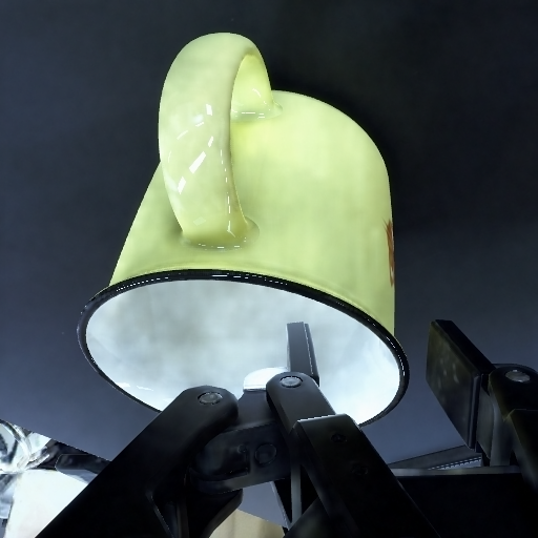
The axial distance from the jaws to the surface at (456,226) is 5.7 centimeters.
Lining the jaws up with the surface at (456,226) requires a translation of 4.5 centimeters to the right and 2.8 centimeters up.
Projected onto the approach axis, the distance from the fingertips to the surface at (487,251) comes to 6.2 centimeters.
The end effector points straight at the surface at (487,251) after shifting 6.1 centimeters to the right and 1.6 centimeters up.
The surface at (19,303) is at a depth of 31.4 centimeters.
The left/right displacement of the surface at (19,303) relative to the tool tip is 17.5 centimeters to the left.
